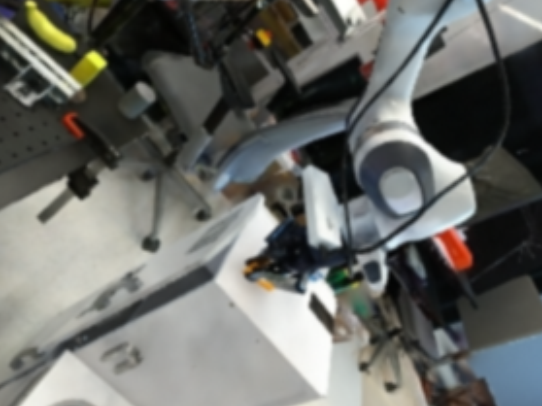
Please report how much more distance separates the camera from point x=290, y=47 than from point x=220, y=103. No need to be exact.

about 87 centimetres

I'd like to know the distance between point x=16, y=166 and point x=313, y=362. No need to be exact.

about 56 centimetres

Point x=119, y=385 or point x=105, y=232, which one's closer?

point x=119, y=385

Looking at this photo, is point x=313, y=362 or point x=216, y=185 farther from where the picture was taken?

point x=216, y=185

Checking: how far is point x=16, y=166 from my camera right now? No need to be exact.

about 53 centimetres

